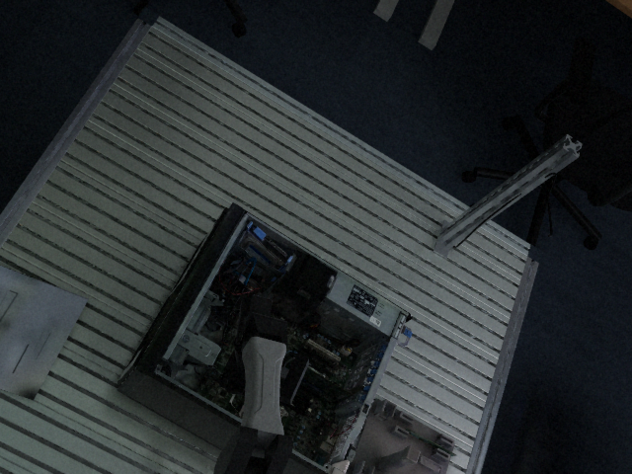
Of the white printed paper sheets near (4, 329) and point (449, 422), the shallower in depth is the white printed paper sheets near (4, 329).
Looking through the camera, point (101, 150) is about 2.0 meters away.
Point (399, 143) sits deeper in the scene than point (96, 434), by 1.7 meters.
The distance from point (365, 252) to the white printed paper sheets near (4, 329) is 0.8 meters.
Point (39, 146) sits 2.8 meters from the camera.
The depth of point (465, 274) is 2.2 meters.
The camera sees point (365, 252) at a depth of 2.1 meters.
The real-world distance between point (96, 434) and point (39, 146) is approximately 1.4 meters.
